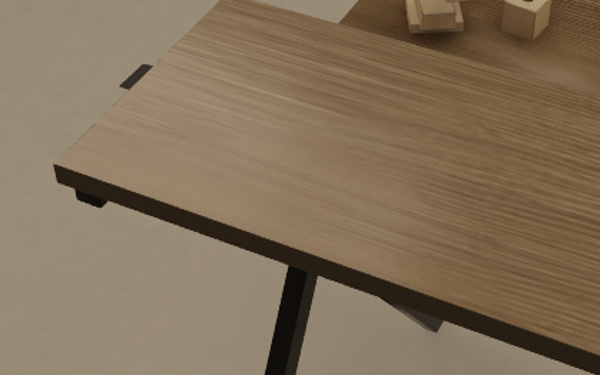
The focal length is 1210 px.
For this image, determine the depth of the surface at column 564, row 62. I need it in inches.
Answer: about 39.1 inches
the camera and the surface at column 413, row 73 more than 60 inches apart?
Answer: no
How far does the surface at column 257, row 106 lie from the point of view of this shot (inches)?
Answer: about 29.5 inches
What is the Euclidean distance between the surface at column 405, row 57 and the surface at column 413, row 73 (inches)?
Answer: about 0.7 inches
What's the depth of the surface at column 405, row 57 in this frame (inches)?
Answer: about 30.7 inches
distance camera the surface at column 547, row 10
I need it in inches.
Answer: about 40.0 inches
